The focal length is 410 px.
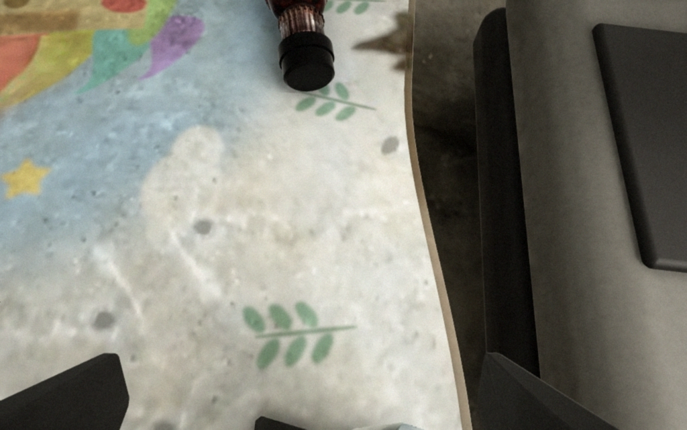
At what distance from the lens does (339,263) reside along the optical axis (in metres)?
0.18

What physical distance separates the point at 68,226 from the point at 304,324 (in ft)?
0.38

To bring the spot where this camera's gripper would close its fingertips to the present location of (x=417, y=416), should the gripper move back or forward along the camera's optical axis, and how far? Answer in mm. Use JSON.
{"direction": "forward", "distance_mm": 69}

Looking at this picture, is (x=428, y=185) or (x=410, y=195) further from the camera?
(x=428, y=185)

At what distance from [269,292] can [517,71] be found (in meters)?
0.31

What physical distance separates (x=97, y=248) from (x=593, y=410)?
0.26m

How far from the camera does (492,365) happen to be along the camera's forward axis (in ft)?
0.27

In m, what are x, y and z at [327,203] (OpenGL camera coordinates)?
(-0.008, 0.005, -0.194)

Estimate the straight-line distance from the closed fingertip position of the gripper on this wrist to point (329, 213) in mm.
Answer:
109

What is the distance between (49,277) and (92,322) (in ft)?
0.09

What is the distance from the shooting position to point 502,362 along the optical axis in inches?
3.13

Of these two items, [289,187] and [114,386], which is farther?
[289,187]

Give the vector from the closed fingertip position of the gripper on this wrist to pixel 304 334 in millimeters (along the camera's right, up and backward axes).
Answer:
(-7, -14, -79)

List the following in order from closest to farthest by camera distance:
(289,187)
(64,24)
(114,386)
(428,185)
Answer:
1. (114,386)
2. (289,187)
3. (64,24)
4. (428,185)

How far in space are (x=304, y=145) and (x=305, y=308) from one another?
0.271ft

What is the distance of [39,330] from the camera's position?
0.16m

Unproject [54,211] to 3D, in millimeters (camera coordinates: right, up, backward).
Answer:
(-131, 1, -185)

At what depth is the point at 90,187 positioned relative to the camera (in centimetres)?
19.1

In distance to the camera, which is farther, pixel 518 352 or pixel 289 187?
pixel 518 352

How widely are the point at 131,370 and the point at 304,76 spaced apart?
0.15 m

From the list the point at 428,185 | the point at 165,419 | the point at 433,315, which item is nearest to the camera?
the point at 165,419

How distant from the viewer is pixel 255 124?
21.1 centimetres

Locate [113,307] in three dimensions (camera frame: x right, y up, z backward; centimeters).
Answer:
(-9.5, -3.8, -16.9)

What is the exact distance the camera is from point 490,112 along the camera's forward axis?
1.347 ft

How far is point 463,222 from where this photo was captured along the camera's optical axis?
46.7 cm

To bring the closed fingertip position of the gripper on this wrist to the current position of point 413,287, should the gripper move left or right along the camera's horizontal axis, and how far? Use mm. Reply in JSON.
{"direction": "right", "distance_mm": 40}

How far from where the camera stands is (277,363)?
164 mm
